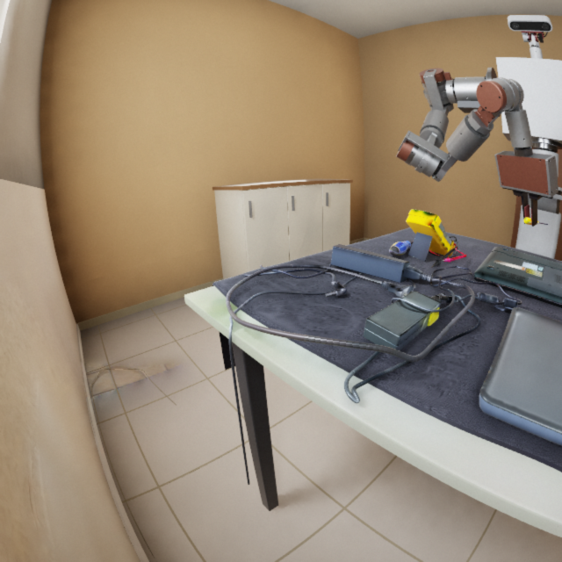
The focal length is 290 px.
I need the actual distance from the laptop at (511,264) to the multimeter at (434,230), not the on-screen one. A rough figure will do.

7 inches

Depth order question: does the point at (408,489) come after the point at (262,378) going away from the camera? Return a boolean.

True

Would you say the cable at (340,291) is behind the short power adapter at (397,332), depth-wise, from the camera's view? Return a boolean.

True

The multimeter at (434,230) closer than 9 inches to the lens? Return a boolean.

False

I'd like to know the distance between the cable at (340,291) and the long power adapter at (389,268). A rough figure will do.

5 inches

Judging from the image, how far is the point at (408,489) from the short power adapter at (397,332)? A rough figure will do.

33 inches

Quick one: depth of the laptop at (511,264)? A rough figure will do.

18 inches

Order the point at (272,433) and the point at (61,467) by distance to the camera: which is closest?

The point at (61,467)

